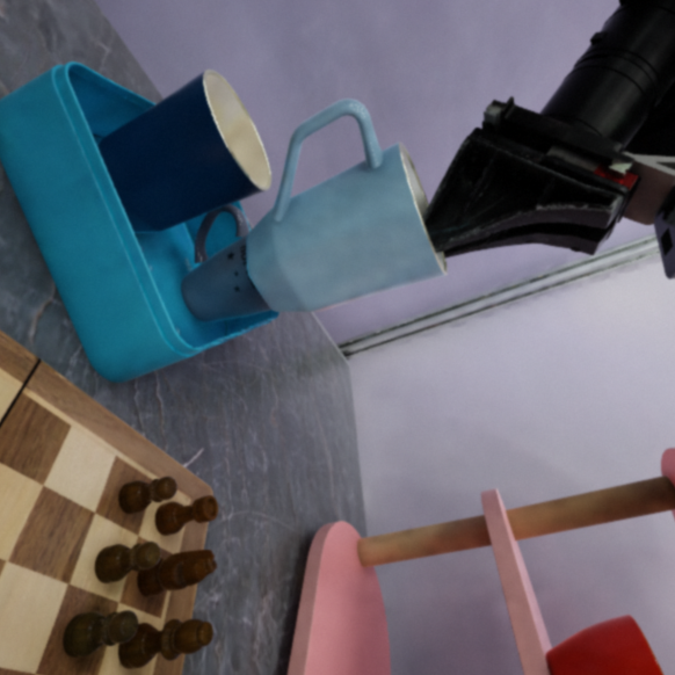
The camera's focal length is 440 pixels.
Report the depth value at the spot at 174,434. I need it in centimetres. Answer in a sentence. The distance from the camera to the spot at 174,434 is 32.2 cm.
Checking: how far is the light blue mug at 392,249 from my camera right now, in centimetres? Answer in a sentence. The light blue mug at 392,249 appears at a camera distance of 24.5 cm.
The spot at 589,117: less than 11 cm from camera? no
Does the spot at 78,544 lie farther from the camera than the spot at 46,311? no
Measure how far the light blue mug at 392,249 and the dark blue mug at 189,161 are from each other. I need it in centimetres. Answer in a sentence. The distance separating the light blue mug at 392,249 and the dark blue mug at 189,161 is roughly 14.7 cm.
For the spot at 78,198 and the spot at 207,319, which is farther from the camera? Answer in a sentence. In terms of distance to the camera, between the spot at 78,198 and the spot at 207,319 the larger belongs to the spot at 207,319.
